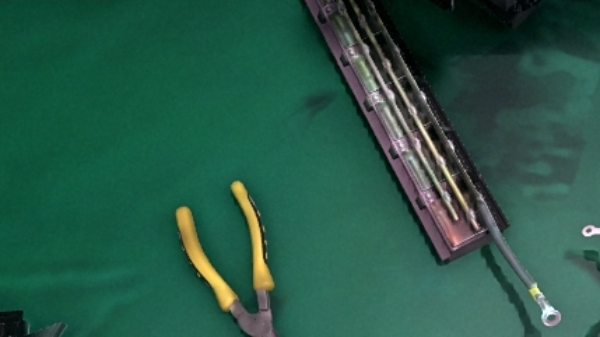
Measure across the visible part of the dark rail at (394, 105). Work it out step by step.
Physical size ≈ 5.2 cm
Endpoints: (368, 122), (429, 84)
Size in the image = sqrt((429 - 368)^2 + (122 - 84)^2) = 72 px
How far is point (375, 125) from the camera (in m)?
0.664
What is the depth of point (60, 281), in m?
0.639
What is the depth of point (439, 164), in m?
0.626
